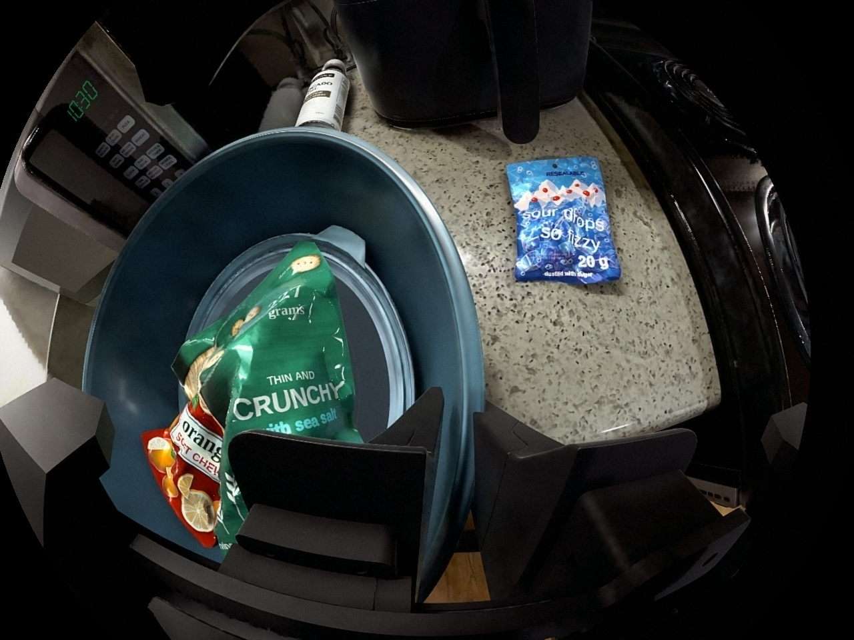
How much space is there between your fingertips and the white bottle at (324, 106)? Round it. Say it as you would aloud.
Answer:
Thirty-three centimetres.
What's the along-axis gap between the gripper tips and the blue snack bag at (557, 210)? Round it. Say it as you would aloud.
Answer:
Twelve centimetres.
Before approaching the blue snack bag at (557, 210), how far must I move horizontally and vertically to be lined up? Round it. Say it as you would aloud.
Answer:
Right: nine centimetres / up: nine centimetres.
